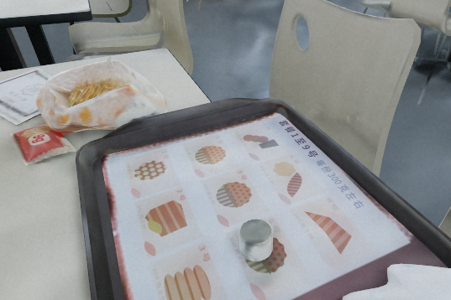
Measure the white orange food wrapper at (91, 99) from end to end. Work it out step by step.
True span ≈ 16.2 cm
Edge pixels: (42, 115), (148, 81)
Apparent span = √((148 − 42)² + (115 − 81)²) = 111 px
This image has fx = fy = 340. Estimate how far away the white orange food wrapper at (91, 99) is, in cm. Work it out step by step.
Depth = focal length × true span / apparent span = 340 × 16.2 / 111 = 49.6 cm
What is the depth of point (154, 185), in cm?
37.9
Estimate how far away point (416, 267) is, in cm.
27.2
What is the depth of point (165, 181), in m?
0.39
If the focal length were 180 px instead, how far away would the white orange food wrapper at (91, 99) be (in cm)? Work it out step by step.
Depth = focal length × true span / apparent span = 180 × 16.2 / 111 = 26.3 cm
